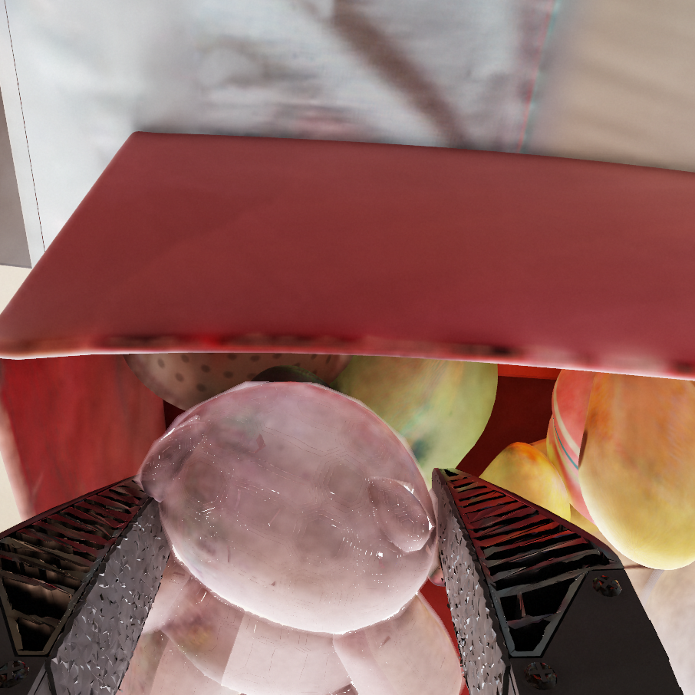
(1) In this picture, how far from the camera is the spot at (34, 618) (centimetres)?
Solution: Around 11.2 centimetres.
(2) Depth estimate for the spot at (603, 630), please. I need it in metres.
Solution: Around 0.109 metres.
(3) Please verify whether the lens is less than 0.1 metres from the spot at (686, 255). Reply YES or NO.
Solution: NO.
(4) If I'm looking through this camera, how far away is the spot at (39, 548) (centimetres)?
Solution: Around 12.9 centimetres.
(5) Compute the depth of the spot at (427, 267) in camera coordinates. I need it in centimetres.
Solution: Around 17.7 centimetres.
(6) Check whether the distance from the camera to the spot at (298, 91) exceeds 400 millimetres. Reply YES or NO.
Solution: NO.
